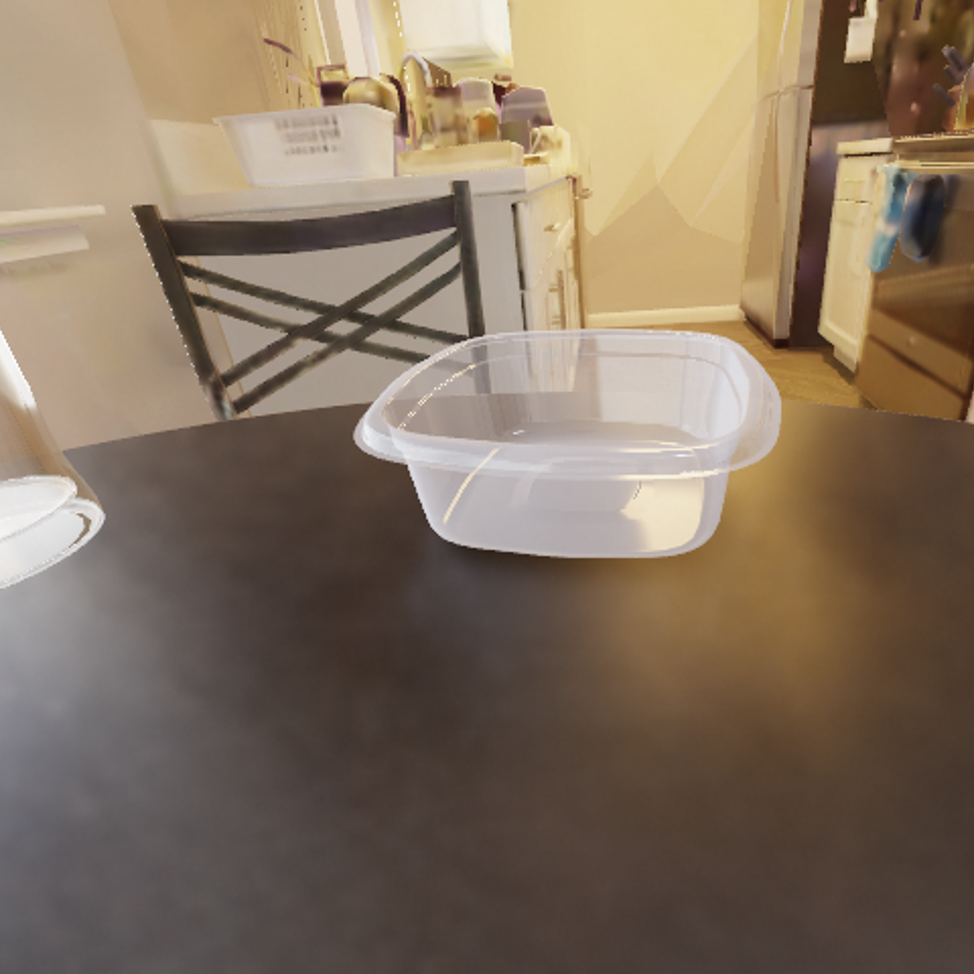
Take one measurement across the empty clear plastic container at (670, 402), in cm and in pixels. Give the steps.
True span ≈ 15.8 cm
Edge pixels: (355, 443), (775, 443)
Span in pixels = 775 - 355 = 420 px
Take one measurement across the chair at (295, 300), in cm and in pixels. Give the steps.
True span ≈ 43.3 cm
Edge pixels: (172, 313), (480, 283)
Span in pixels = √((480 - 172)² + (313 - 283)²) = 309 px
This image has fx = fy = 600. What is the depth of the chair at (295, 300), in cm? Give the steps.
Distance = focal length · true span / span in pixels = 600 · 43.3 / 309 = 84.1 cm
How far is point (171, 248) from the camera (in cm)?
81.7
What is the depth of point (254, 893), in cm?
13.7
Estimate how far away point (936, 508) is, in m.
0.26
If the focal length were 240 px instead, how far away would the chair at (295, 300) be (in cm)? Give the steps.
Distance = focal length · true span / span in pixels = 240 · 43.3 / 309 = 33.6 cm
